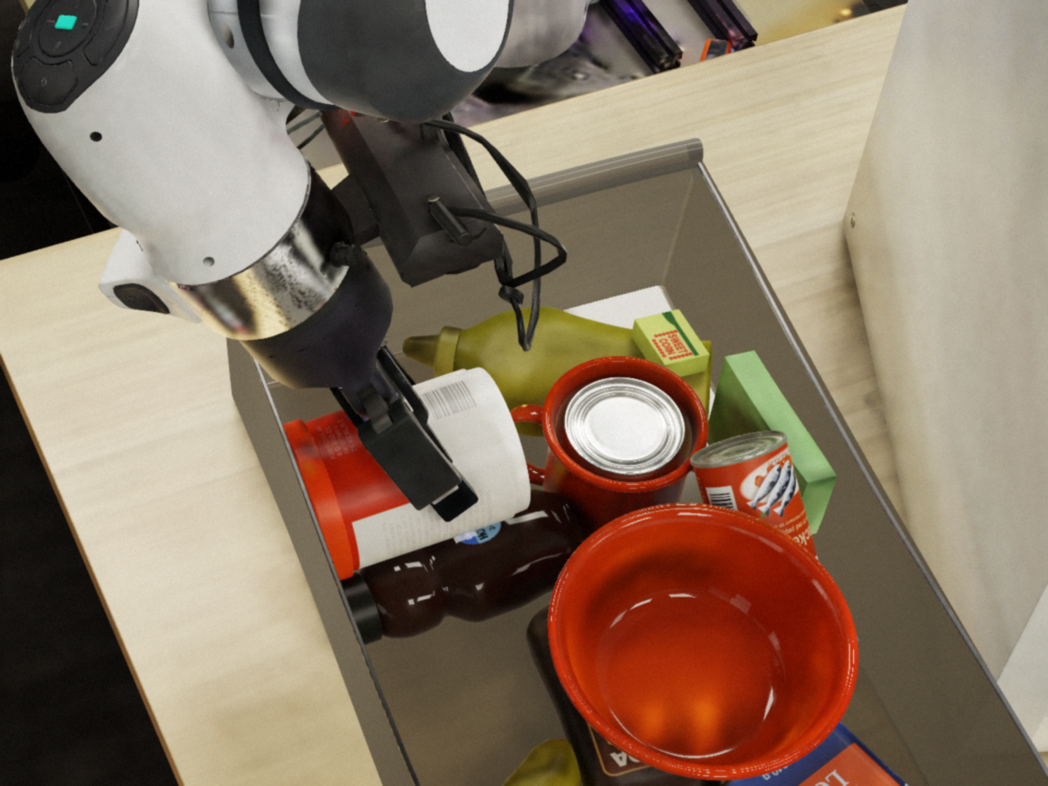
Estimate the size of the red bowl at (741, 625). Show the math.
Actual span ≈ 15.9 cm
Opposite edges: (560, 570), (844, 712)
Span in pixels = √((844 − 560)² + (712 − 570)²) = 318 px
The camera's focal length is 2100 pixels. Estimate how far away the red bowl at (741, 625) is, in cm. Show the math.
Depth = focal length × actual span ÷ span in pixels = 2100 × 15.9 ÷ 318 = 105.0 cm
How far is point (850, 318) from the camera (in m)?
1.33
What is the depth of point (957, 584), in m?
1.14
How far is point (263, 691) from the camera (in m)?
1.13
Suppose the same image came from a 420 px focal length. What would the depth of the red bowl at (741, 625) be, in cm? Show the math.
Depth = focal length × actual span ÷ span in pixels = 420 × 15.9 ÷ 318 = 21.0 cm
